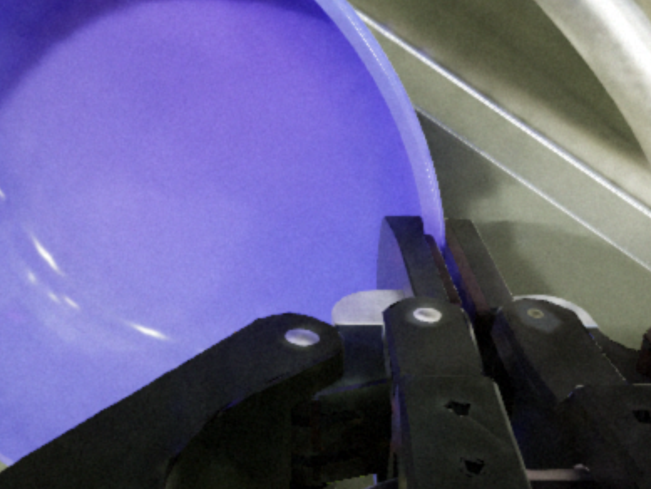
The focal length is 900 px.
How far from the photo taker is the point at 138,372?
0.763 feet

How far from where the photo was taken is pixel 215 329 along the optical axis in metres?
0.232

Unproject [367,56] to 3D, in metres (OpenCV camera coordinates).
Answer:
(0.007, -0.030, 0.146)

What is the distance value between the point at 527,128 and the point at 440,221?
0.094 metres

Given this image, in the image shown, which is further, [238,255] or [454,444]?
[238,255]

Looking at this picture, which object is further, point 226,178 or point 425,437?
point 226,178

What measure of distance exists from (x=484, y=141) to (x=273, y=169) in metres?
0.048

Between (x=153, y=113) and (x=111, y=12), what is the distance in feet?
0.081

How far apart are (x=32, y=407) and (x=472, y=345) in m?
0.140

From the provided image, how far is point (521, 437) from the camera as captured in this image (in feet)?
0.393

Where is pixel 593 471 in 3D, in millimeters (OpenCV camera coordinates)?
(29, 24, 100)

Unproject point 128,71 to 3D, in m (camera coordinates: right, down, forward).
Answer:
(-0.046, -0.041, 0.210)

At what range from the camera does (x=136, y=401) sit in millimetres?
104

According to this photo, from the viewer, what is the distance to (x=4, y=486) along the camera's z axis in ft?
0.292

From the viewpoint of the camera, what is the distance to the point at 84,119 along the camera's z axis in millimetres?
218

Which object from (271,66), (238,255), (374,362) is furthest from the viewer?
(238,255)

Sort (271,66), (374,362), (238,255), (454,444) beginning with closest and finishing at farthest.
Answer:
1. (454,444)
2. (374,362)
3. (271,66)
4. (238,255)

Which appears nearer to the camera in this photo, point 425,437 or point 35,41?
point 425,437

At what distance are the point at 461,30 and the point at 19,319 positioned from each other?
158mm

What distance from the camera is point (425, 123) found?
0.664 ft

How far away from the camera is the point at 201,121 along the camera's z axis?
210 mm

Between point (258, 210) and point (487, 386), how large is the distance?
0.121 metres

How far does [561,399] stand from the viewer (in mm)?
110
